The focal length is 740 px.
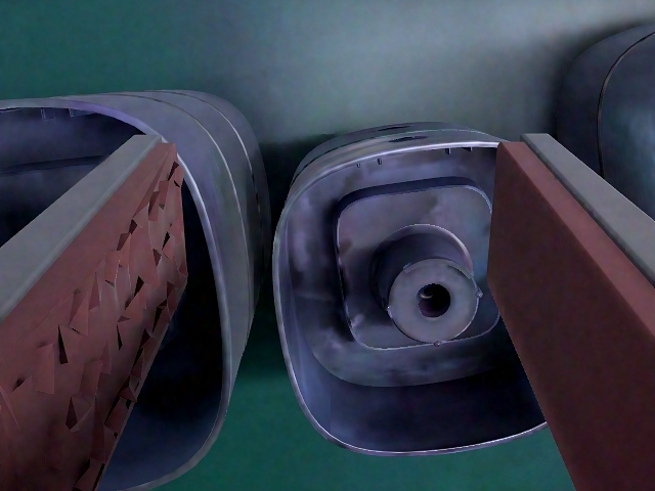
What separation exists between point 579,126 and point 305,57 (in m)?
0.095

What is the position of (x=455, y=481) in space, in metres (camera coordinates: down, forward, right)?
(0.094, 0.295, 0.051)

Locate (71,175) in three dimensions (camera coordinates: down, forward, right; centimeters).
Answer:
(-1.6, 16.8, -5.8)

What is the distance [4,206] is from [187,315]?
1.99 inches

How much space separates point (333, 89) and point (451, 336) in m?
0.107

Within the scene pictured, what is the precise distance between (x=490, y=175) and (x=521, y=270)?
0.149m

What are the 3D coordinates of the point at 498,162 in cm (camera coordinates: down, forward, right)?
(-1.0, 9.1, 2.1)

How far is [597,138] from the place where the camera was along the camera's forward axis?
22.2cm

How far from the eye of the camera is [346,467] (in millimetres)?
294

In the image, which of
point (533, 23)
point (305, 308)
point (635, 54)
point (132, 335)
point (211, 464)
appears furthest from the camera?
point (211, 464)

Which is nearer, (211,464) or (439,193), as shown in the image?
(439,193)

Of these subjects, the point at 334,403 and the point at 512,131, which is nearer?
the point at 334,403

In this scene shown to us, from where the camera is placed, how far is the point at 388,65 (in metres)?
0.259

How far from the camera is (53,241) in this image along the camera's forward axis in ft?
0.197

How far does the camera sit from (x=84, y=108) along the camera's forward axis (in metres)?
0.135

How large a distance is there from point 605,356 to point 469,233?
16.3cm

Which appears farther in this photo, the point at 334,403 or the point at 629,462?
the point at 334,403

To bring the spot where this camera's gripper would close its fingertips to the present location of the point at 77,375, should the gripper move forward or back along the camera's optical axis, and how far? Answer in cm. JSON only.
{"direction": "back", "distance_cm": 3.8}

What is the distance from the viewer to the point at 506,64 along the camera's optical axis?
0.259m

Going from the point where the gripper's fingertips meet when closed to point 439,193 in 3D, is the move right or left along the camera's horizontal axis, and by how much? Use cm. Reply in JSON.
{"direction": "right", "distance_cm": 3.1}

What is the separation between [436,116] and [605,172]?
0.215 feet

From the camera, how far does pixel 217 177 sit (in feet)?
0.536

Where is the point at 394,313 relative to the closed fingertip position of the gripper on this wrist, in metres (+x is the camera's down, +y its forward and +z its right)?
(0.022, 0.099, 0.016)

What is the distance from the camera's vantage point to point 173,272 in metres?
0.090

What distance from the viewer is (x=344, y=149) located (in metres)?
0.210

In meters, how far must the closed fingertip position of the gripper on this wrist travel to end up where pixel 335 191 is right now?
0.130

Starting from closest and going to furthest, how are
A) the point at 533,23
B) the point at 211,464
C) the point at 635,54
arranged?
the point at 635,54 < the point at 533,23 < the point at 211,464
